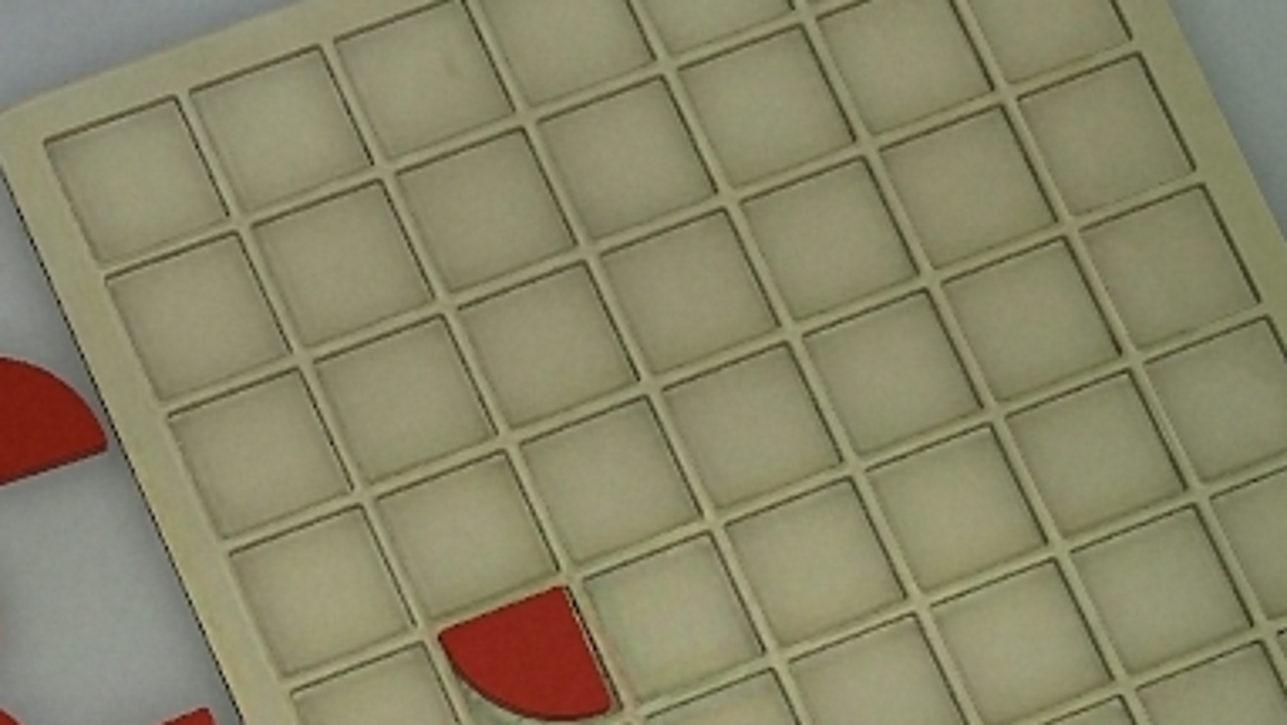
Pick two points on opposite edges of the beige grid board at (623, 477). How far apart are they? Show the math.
Physical size ≈ 21.7 cm
Opposite edges: (209, 644), (1273, 217)
Size in the image = √((1273 - 209)² + (644 - 217)²) = 1146 px
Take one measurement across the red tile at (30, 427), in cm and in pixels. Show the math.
Physical size ≈ 2.3 cm
Opposite edges: (7, 357), (45, 472)
Size in the image = √((45 - 7)² + (472 - 357)²) = 121 px
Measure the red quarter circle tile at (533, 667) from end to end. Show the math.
Physical size ≈ 2.3 cm
Opposite edges: (474, 691), (589, 645)
Size in the image = √((589 - 474)² + (691 - 645)²) = 124 px
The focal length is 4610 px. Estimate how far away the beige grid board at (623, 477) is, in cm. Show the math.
Depth = focal length · physical size / size in the image = 4610 · 21.7 / 1146 = 87.3 cm
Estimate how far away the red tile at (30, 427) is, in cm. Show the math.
Depth = focal length · physical size / size in the image = 4610 · 2.3 / 121 = 87.6 cm
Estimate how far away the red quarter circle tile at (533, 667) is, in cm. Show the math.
Depth = focal length · physical size / size in the image = 4610 · 2.3 / 124 = 85.5 cm
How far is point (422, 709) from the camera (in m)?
0.838
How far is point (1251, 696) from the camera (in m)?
0.846
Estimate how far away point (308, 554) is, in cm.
84.4
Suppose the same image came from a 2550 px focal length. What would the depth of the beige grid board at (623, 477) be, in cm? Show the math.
Depth = focal length · physical size / size in the image = 2550 · 21.7 / 1146 = 48.3 cm
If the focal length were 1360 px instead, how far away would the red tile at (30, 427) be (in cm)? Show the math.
Depth = focal length · physical size / size in the image = 1360 · 2.3 / 121 = 25.9 cm
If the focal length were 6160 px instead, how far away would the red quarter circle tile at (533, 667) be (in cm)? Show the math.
Depth = focal length · physical size / size in the image = 6160 · 2.3 / 124 = 114.3 cm
